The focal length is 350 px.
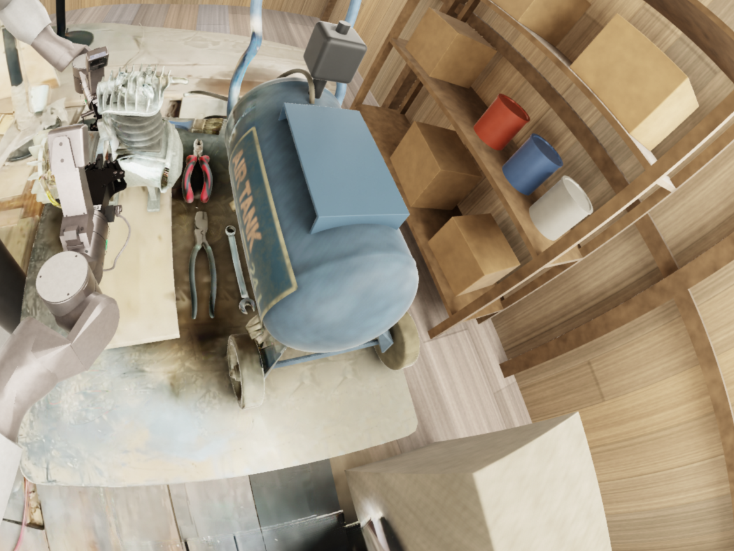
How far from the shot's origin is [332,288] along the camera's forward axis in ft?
1.188

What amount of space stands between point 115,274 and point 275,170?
344mm

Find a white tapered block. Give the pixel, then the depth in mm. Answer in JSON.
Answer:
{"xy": [41, 91], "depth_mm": 1193}

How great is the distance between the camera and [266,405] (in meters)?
0.517

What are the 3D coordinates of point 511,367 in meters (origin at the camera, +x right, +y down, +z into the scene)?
(0.733, 0.473, 1.616)

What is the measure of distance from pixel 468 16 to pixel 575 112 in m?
0.860

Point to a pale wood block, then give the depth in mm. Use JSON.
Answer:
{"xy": [11, 120], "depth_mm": 1104}

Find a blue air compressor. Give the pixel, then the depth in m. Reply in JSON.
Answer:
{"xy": [330, 296], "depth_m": 0.364}

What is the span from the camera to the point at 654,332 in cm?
102.8

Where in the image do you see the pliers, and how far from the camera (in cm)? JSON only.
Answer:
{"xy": [202, 228], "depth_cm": 60.4}

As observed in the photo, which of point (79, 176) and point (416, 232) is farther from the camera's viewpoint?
point (416, 232)

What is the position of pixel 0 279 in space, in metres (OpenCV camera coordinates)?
(-0.650, 0.012, 0.368)

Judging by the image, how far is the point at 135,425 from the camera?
16.14 inches

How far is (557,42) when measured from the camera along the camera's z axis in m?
1.068

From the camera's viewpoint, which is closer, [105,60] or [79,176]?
[79,176]

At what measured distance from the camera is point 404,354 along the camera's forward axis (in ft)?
1.827

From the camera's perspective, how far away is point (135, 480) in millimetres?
369

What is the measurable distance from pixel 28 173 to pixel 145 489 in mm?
1572

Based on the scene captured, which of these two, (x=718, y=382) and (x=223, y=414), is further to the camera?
(x=718, y=382)

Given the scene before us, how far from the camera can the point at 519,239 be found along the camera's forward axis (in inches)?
62.79

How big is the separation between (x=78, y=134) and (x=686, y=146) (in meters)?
1.169

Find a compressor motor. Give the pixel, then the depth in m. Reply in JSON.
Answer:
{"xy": [162, 145], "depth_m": 0.495}
